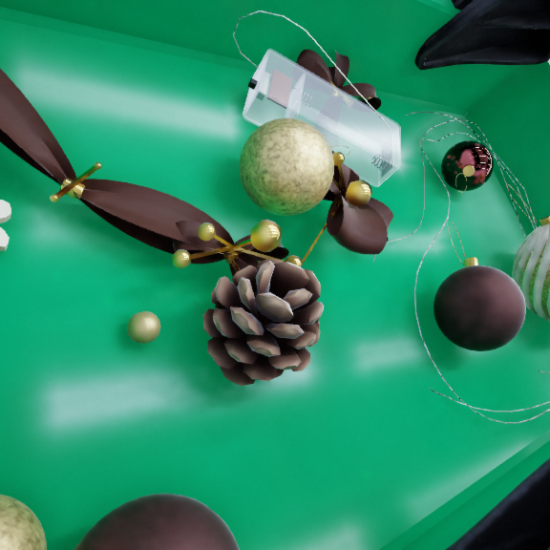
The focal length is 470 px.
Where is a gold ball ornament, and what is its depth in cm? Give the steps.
Location: (277, 158)
Edge pixels: (243, 145), (329, 188)
Size in the image = sqrt((329 - 243)^2 + (188 - 145)^2) = 96 px
Physical size ≈ 3.7 cm
Depth = focal length * physical size / size in the image = 470 * 3.7 / 96 = 18.1 cm
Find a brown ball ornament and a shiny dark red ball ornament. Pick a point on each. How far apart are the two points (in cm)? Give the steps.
Brown ball ornament: pixel (462, 316), depth ≈ 20.3 cm
Shiny dark red ball ornament: pixel (469, 158), depth ≈ 27.0 cm
Gap in the image plane ≈ 9.0 cm
Depth gap = 27.0 - 20.3 = 6.7 cm
Distance = sqrt(gap in the image plane^2 + depth gap^2) = sqrt(9.0^2 + 6.7^2) = 11.2 cm
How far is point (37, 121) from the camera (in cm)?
13.6
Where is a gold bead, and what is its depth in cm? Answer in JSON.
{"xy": [143, 330], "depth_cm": 13.7}
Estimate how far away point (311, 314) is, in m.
0.136
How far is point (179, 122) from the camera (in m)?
0.190
